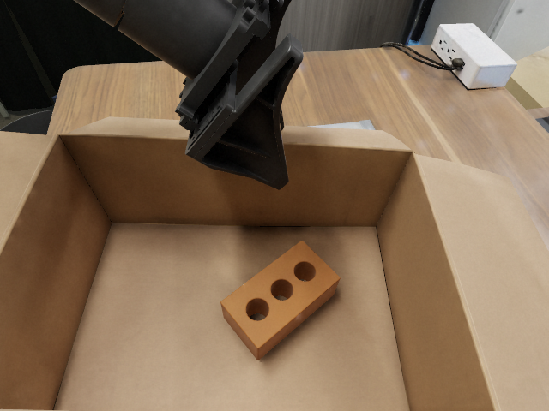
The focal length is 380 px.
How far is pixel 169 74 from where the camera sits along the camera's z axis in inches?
25.25

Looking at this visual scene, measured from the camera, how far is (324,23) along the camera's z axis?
71.92 inches

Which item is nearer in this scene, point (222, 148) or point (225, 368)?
point (222, 148)

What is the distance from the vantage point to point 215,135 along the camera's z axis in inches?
9.56

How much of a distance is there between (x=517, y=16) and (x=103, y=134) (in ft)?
5.788

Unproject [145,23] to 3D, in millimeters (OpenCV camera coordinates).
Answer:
(-76, -108, 225)

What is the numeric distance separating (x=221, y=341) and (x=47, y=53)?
1.829 meters

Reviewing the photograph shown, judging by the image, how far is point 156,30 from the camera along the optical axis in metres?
0.228

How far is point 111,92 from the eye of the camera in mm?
604

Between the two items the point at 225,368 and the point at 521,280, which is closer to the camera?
the point at 521,280

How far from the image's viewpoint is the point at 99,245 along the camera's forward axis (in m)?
0.398

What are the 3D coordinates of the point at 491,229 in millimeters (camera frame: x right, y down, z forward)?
(171, 19, 301)

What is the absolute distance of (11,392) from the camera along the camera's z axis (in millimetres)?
267

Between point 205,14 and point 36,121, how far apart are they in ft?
4.096

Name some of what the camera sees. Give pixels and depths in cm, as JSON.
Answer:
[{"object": "orange-brown block", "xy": [273, 330], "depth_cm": 32.1}]

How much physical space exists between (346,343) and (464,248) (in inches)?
5.66

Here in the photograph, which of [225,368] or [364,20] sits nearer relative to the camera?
[225,368]

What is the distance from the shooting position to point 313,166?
35.0 centimetres
